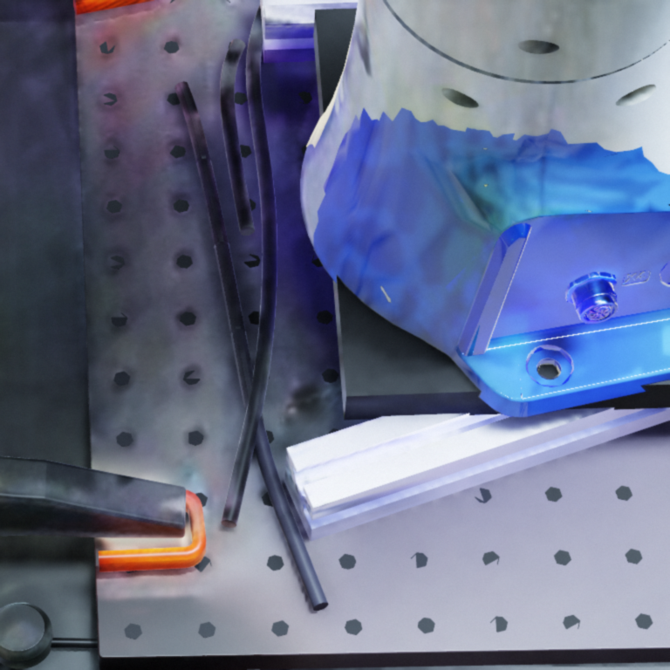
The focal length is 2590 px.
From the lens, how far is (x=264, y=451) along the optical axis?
3.043 ft

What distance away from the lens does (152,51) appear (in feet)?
3.367

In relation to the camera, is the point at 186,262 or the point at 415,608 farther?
the point at 186,262

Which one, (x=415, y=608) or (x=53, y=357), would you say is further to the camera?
(x=53, y=357)

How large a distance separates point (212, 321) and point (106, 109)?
0.105m

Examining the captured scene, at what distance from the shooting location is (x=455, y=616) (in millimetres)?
904

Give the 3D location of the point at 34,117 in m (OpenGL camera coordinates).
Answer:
(-0.119, 0.086, -1.023)

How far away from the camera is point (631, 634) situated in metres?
0.903

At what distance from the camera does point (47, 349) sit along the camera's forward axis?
3.174 ft

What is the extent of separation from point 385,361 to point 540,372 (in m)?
0.055

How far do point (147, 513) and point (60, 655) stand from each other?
0.059 meters

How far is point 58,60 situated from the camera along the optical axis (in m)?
1.038

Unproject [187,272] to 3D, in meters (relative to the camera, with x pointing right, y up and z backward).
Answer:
(-0.056, 0.023, -0.973)

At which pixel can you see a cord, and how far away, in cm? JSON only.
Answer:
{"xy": [196, 125], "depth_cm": 100.1}

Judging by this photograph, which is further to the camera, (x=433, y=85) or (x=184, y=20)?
(x=184, y=20)

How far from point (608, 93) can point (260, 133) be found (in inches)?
8.43

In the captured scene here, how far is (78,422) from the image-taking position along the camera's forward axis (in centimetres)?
95.2

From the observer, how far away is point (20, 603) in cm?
90.3
